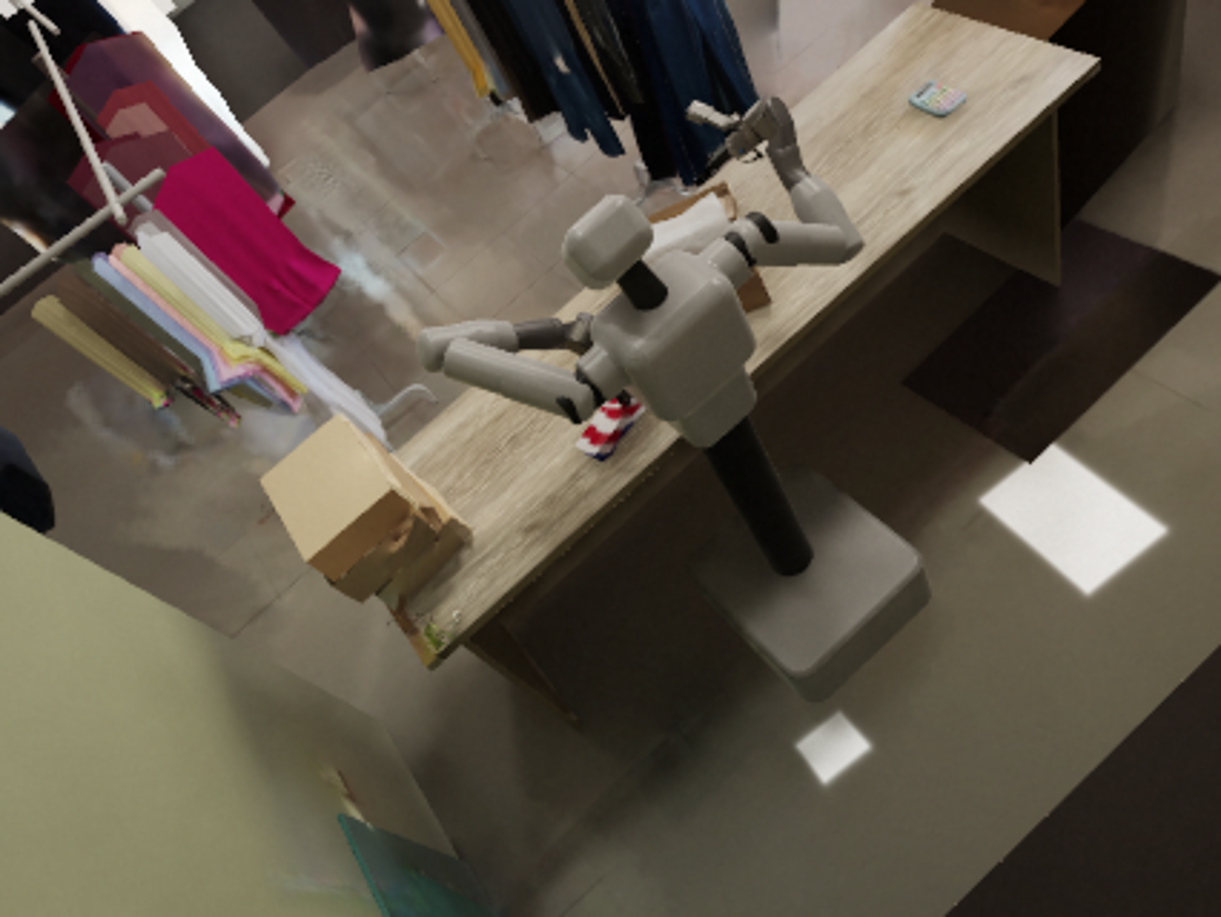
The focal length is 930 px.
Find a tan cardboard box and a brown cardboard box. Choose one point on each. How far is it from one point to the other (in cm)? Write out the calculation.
Tan cardboard box: at (319, 508), depth ~ 201.4 cm
Brown cardboard box: at (356, 588), depth ~ 207.1 cm
Difference in the image plane ~ 19.2 cm
Depth difference = 207.1 - 201.4 = 5.7 cm
Total distance = sqrt(difference in the image plane**2 + depth difference**2) = sqrt(19.2**2 + 5.7**2) = 20.0 cm
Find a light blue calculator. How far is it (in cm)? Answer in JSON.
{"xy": [932, 104], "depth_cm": 240.0}
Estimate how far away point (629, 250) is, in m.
1.627
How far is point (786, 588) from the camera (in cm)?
250.8
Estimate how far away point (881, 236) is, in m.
2.252
